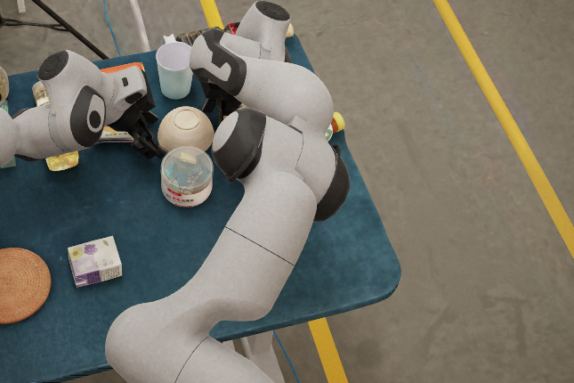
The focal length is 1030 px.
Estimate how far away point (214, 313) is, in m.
1.377
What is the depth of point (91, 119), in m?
1.831
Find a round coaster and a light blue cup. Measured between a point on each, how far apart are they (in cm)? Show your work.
Round coaster: at (8, 272), depth ~ 187.7 cm
Light blue cup: at (168, 61), depth ~ 218.4 cm
Offset in the image plane ~ 47.5 cm
Depth offset = 218.4 - 187.7 = 30.7 cm
Total distance = sqrt(offset in the image plane**2 + depth offset**2) = sqrt(47.5**2 + 30.7**2) = 56.6 cm
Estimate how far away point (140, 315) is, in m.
1.395
